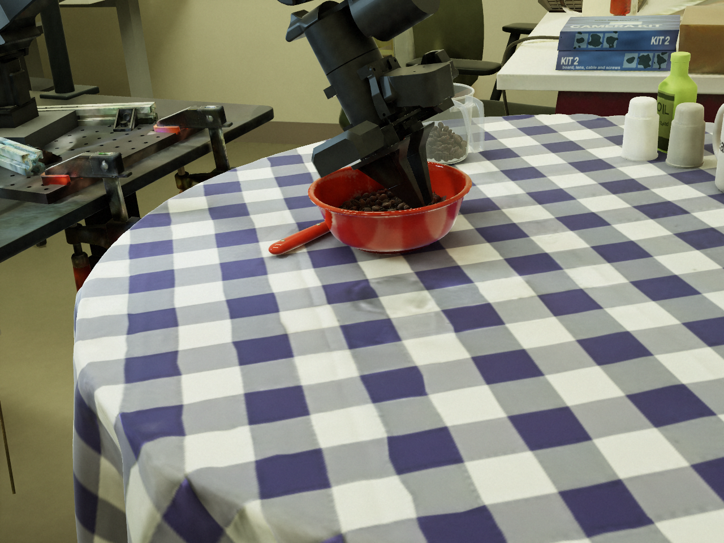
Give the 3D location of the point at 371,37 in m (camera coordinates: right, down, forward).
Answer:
(0.009, -0.223, 0.828)

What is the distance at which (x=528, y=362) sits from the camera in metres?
0.650

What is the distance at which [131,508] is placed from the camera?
0.602 metres

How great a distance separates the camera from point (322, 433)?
58.5 cm

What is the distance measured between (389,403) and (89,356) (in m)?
0.252

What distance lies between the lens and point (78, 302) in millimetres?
797

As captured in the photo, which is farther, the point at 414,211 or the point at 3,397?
the point at 3,397

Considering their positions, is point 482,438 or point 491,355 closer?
point 482,438

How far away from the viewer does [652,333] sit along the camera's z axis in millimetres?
679

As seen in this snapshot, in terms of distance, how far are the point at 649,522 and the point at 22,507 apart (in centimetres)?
148.7

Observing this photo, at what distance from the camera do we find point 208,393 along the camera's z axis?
0.638 m

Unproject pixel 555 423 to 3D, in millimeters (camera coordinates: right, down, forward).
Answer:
(129, 101, 579)

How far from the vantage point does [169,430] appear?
59.7cm

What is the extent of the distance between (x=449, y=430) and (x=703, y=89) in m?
1.075

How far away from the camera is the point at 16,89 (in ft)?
3.657

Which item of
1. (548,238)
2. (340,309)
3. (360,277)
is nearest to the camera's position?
(340,309)

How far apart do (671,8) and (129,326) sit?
1.722m
